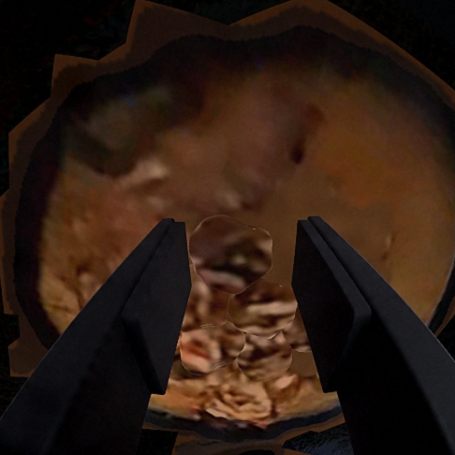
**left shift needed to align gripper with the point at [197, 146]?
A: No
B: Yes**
B

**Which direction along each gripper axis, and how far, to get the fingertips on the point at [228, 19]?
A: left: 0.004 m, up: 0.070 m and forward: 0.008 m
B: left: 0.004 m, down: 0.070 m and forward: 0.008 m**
A

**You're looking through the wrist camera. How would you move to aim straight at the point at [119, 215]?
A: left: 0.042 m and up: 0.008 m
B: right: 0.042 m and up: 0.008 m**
A

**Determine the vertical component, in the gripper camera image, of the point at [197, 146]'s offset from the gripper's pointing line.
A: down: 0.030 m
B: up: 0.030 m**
B

